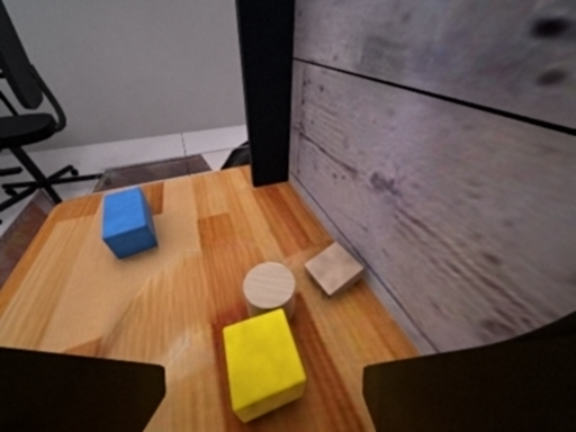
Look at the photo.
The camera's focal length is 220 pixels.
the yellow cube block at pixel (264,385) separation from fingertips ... 1.0 centimetres
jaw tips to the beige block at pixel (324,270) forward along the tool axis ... 7.5 centimetres
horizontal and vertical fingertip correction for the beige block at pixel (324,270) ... 3.5 centimetres to the right, then 1.6 centimetres up
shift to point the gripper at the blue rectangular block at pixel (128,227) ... 11.2 centimetres to the left, then 4.5 centimetres up
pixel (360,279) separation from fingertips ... 10.4 centimetres
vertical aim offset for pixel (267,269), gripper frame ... 2.4 centimetres up
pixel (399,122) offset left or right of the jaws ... 6.1 centimetres to the right
